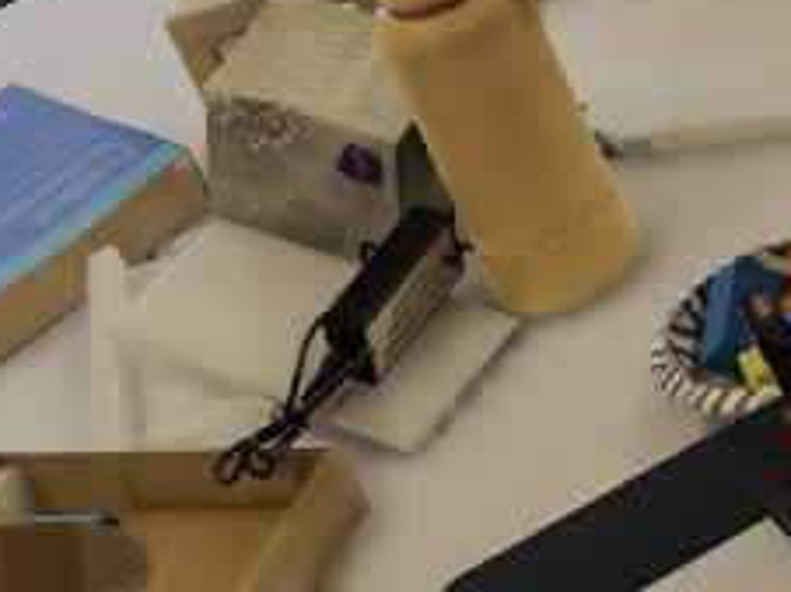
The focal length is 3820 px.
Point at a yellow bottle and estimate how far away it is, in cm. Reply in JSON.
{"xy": [498, 89], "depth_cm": 214.9}
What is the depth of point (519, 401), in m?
2.165
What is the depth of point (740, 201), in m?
2.252
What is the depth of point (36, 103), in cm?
262.1
